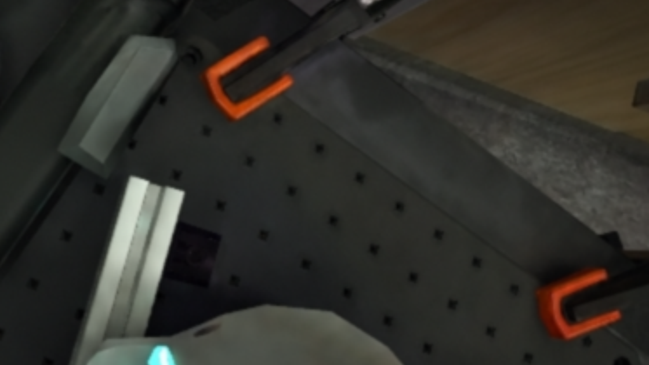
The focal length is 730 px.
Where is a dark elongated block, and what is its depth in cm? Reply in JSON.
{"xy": [77, 79], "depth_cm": 31.3}
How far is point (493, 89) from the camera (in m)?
1.18
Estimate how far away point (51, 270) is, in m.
0.33
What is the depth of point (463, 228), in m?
0.37
